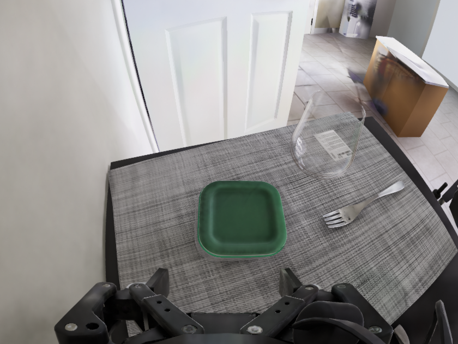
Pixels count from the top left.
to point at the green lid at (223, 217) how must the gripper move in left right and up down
1 mm to the left, 42 mm up
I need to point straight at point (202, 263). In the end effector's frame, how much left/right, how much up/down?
25 mm to the left, 12 mm down
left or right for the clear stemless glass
right
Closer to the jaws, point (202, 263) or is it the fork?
point (202, 263)
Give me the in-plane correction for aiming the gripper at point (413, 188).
302 mm to the right, 61 mm up
